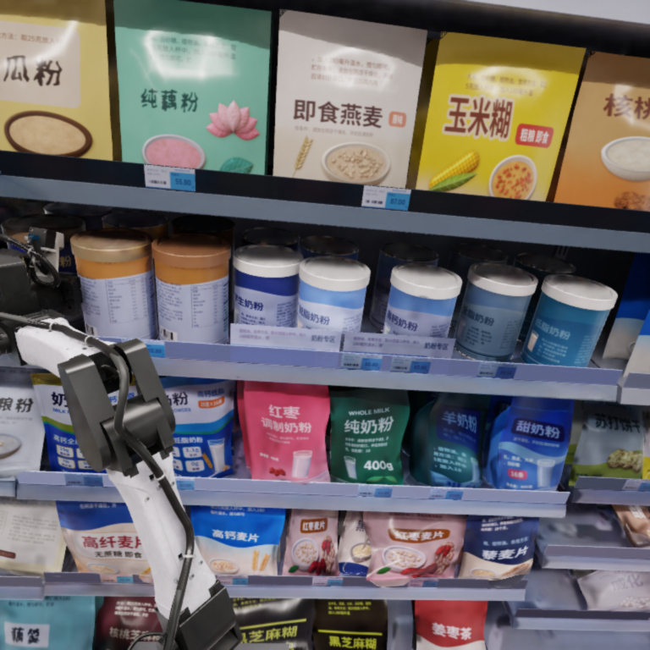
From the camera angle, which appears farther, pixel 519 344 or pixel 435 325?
pixel 519 344

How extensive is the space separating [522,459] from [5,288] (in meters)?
1.015

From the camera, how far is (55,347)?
56.0 centimetres

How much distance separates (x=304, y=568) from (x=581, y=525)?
2.423 ft

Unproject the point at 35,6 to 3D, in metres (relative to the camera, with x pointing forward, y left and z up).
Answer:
(0.652, 0.407, 0.448)

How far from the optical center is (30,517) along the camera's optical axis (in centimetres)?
111.4

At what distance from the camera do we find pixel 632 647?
142.4 cm

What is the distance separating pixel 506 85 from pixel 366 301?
0.576 meters

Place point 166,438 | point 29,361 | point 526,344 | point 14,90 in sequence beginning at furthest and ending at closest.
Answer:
point 526,344 → point 14,90 → point 29,361 → point 166,438

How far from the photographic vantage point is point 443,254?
113.6 cm

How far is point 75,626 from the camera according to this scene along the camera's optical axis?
1.185 meters

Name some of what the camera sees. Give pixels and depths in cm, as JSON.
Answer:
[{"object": "pale blue can", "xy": [430, 287], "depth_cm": 80.4}]

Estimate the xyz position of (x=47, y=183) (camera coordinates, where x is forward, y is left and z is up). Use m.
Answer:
(0.690, 0.412, 0.211)

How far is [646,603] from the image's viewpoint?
4.151ft

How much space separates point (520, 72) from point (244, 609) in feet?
4.721

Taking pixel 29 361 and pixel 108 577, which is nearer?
pixel 29 361

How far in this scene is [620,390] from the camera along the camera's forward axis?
91.0 centimetres

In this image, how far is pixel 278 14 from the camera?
2.952ft
